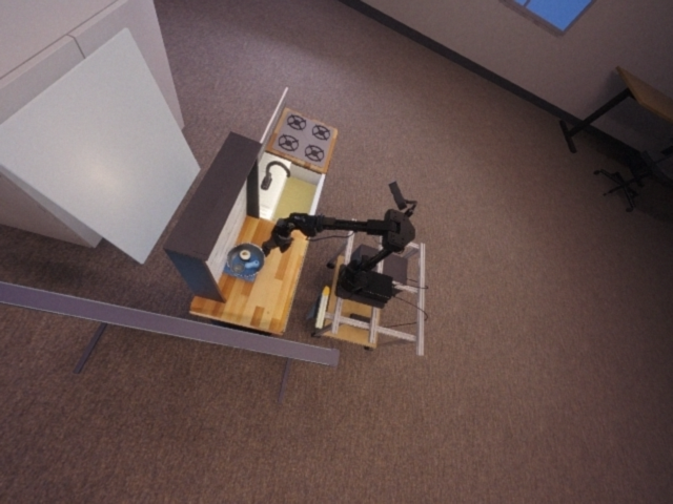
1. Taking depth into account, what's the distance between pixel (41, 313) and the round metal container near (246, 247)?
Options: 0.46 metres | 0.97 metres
0.97 metres
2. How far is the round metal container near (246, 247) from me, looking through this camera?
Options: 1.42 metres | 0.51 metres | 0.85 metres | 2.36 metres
0.85 metres
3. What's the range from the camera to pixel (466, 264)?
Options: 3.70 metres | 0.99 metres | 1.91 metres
1.91 metres
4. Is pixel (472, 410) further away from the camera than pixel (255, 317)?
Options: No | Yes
Yes
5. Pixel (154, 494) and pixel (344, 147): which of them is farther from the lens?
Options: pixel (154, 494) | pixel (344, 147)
pixel (344, 147)
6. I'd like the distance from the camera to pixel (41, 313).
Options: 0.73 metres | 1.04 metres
1.04 metres
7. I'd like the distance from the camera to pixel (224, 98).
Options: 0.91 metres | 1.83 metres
1.83 metres
